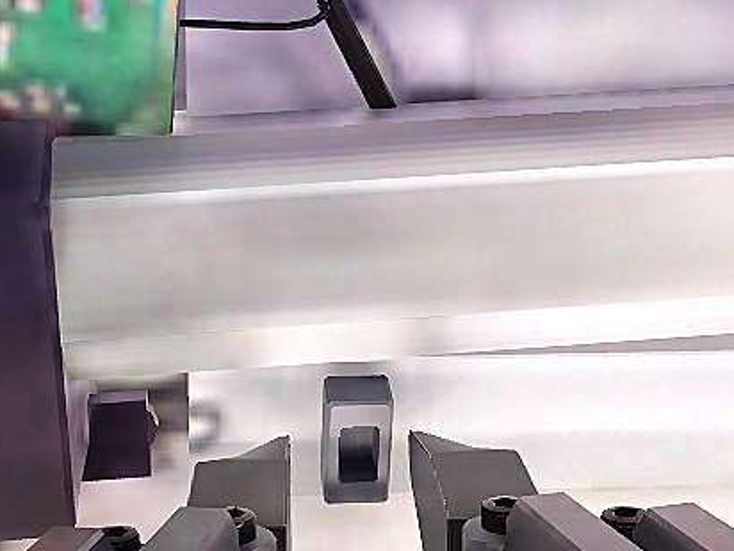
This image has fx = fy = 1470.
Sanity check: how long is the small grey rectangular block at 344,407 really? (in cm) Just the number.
2.1
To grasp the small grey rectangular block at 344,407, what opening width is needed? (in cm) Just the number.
1.1
